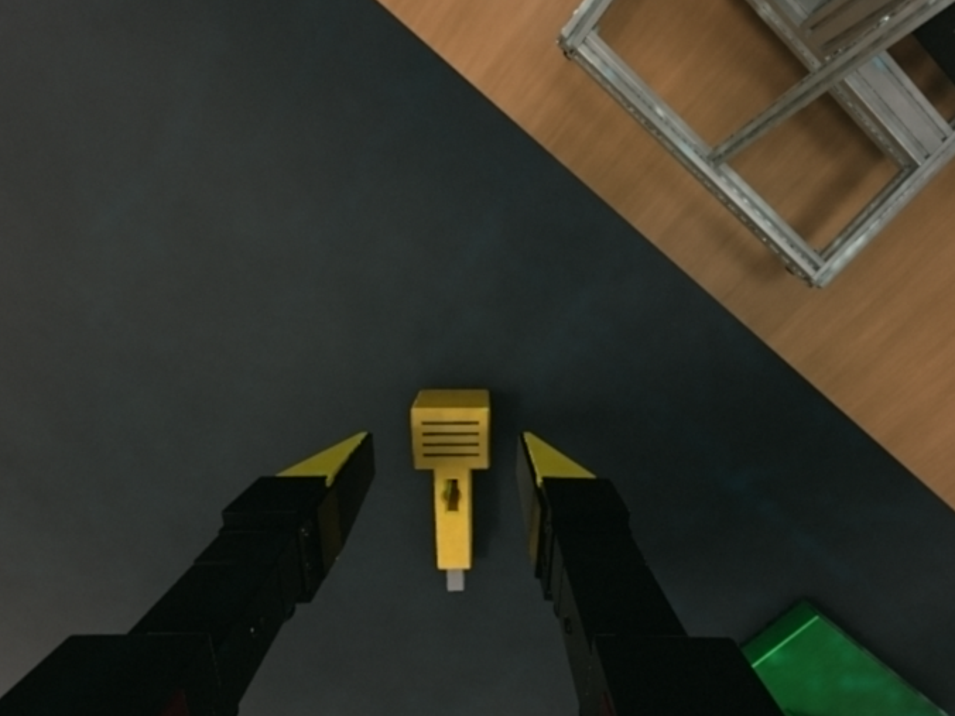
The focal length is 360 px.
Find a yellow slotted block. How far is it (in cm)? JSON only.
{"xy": [445, 421], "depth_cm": 13.7}
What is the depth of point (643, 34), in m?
0.769
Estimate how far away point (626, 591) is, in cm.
7.1
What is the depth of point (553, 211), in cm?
14.0
